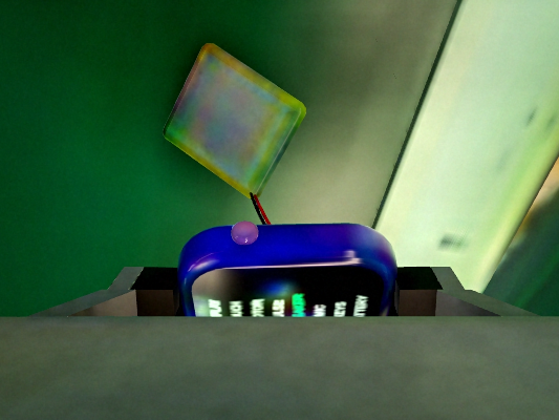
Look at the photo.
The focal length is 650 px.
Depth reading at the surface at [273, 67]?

It's roughly 6.8 inches from the lens.

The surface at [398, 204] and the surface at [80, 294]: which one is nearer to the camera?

The surface at [398, 204] is closest.

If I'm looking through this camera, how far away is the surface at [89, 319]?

4.3 inches, roughly.

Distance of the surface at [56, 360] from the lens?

Close to 3.7 inches.

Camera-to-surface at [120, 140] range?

That's 7.4 inches.

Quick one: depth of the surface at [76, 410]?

It's about 3.3 inches away.

